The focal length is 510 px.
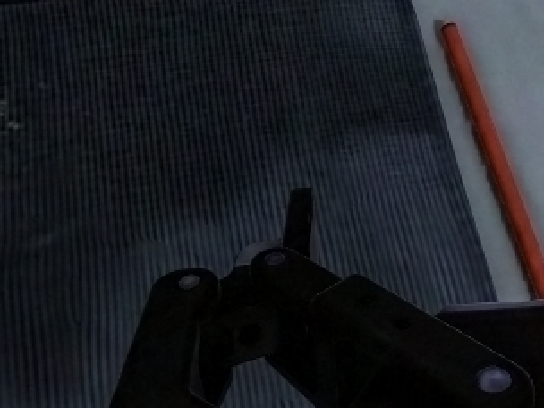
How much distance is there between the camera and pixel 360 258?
0.211 m

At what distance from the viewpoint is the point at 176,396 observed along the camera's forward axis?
0.087 m

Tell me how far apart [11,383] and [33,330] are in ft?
0.059

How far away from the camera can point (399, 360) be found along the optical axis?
0.080 metres

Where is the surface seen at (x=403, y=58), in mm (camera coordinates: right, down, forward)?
(63, -69, 228)

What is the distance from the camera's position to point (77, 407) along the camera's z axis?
7.91 inches

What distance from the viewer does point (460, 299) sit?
208mm

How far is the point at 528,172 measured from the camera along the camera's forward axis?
0.726 ft

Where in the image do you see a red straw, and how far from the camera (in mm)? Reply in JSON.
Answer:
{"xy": [476, 113], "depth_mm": 219}

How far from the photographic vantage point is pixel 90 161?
21.7 cm

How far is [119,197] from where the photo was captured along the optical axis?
21.5cm

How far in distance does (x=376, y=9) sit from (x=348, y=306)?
0.602ft

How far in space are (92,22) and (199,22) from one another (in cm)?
4.5

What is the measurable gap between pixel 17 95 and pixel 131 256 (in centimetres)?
8.2

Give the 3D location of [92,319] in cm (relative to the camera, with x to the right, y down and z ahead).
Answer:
(-6.4, 4.1, 20.6)
